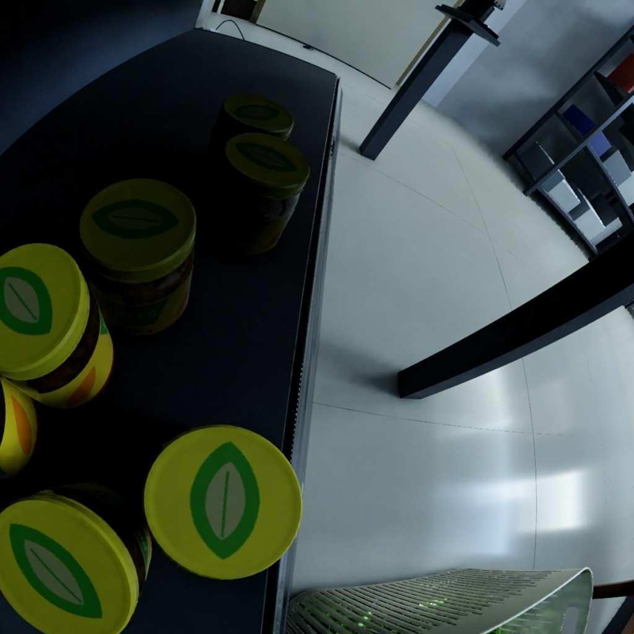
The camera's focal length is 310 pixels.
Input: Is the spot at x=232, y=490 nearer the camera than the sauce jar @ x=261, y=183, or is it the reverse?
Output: The spot at x=232, y=490
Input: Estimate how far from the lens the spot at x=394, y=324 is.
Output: 20.4 in
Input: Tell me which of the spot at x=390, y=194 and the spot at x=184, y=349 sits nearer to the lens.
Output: The spot at x=184, y=349
